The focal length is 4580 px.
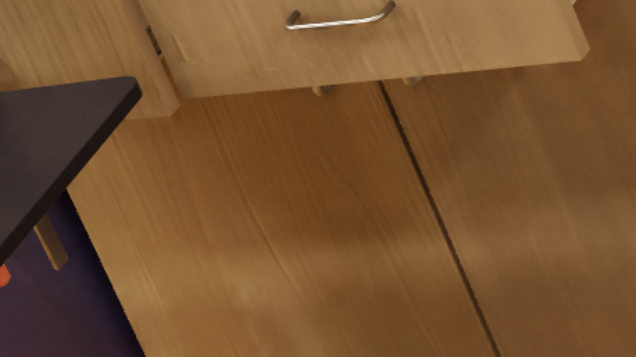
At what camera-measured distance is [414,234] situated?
4.532 m

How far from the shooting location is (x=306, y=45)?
13.333ft

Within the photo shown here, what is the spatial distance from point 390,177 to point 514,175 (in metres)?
0.140

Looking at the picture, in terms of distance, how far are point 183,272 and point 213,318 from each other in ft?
0.194

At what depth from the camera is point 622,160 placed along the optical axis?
4.352 metres

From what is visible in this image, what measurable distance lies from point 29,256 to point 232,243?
0.246 m

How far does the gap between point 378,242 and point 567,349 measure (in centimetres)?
21.7

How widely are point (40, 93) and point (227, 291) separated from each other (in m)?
0.713

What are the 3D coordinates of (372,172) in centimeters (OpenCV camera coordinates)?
(5.4, -0.5, 451.1)

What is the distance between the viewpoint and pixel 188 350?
15.679 feet

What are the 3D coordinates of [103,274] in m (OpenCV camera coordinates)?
(-0.226, 0.101, 4.830)

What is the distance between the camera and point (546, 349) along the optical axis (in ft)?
14.897

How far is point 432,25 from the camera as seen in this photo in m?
3.982

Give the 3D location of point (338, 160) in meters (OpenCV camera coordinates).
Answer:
(0.020, -0.018, 4.523)

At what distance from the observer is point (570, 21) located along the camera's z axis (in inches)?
154.13

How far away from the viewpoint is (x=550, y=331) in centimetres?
452.4

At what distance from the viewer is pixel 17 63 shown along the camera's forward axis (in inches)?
166.08
